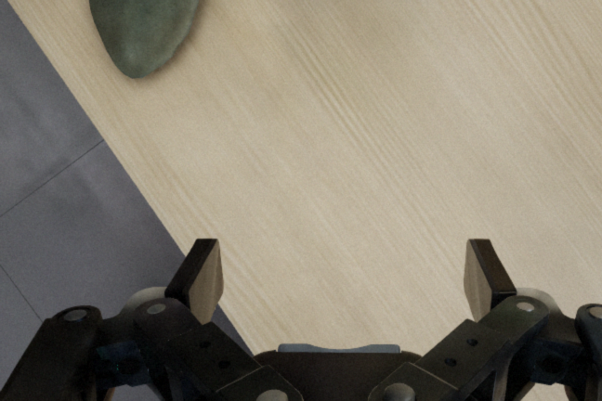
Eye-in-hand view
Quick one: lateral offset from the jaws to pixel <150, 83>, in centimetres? 14 cm left.
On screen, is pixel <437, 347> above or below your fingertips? Below.
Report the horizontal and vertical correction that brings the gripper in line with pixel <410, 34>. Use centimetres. 4 cm right; 4 cm up.
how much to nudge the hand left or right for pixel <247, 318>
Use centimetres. 7 cm left.
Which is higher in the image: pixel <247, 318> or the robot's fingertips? The robot's fingertips.
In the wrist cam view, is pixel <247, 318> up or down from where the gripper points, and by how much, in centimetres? 13 cm down.
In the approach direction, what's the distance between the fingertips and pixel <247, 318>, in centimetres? 13 cm.
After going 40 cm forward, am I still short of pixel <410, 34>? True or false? False.
